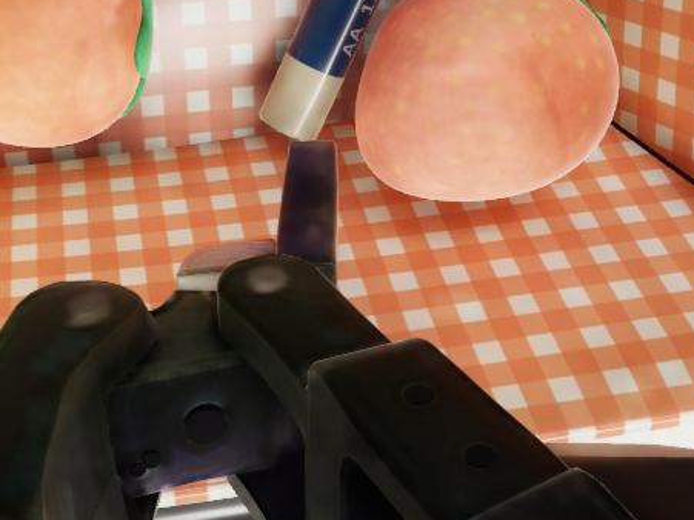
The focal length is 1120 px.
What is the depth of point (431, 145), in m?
0.206
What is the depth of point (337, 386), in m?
0.096
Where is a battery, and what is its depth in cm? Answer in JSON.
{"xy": [356, 2], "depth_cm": 23.9}
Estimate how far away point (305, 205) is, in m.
0.141
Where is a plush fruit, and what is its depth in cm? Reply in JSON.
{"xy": [496, 96], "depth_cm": 19.8}
